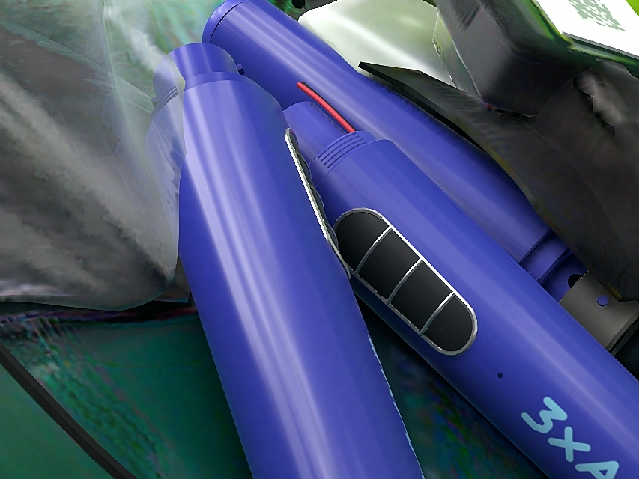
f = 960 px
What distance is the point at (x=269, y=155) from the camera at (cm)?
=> I'd estimate 24.2 centimetres.
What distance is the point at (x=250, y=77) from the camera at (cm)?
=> I'd estimate 33.1 centimetres.
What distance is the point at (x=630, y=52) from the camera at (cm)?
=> I'd estimate 29.4 centimetres.
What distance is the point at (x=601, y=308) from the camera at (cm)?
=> I'd estimate 27.8 centimetres.
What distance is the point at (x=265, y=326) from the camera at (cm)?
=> I'd estimate 20.8 centimetres.
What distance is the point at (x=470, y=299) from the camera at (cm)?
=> I'd estimate 25.2 centimetres.
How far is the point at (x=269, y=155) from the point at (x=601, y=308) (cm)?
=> About 11.0 centimetres, straight-line.
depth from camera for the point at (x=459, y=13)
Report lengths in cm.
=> The camera is 31.8 centimetres from the point at (x=459, y=13).
